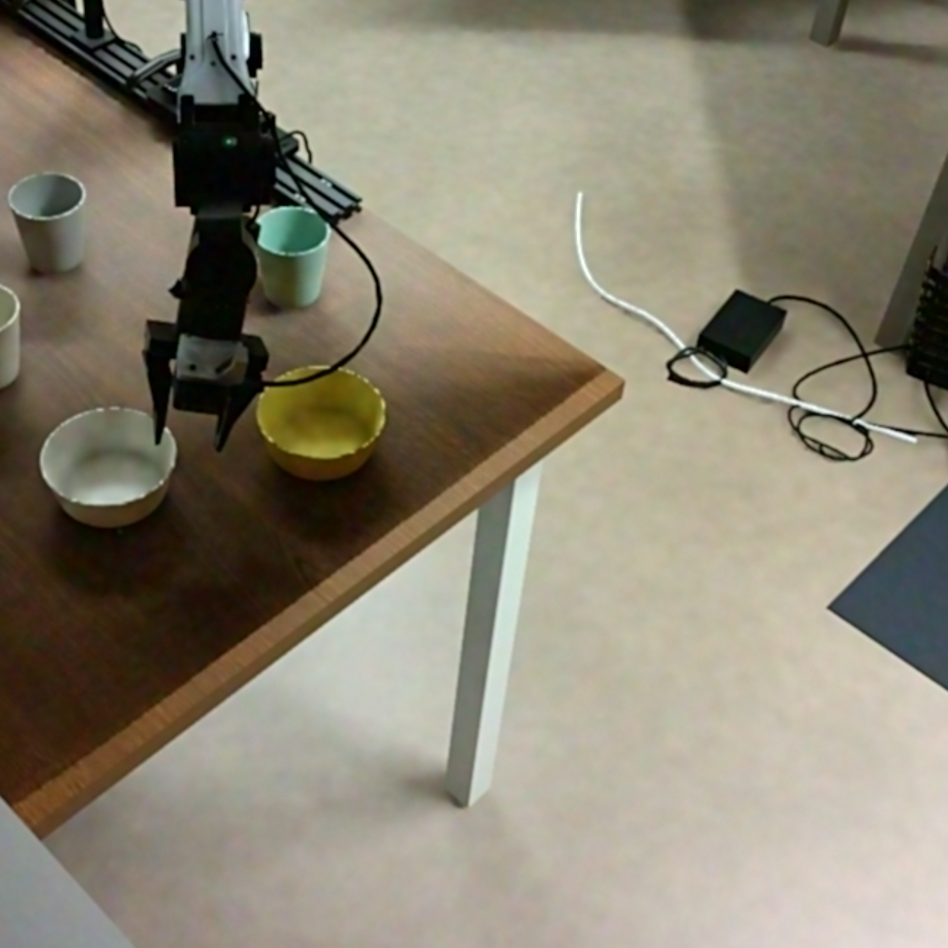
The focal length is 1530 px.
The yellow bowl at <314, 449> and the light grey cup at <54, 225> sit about 0.4 metres from each other.
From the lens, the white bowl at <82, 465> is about 1.4 metres away.
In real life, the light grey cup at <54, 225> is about 0.1 metres long.
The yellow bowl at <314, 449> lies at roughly 1.4 metres from the camera.
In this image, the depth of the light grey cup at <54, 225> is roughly 1.5 metres.
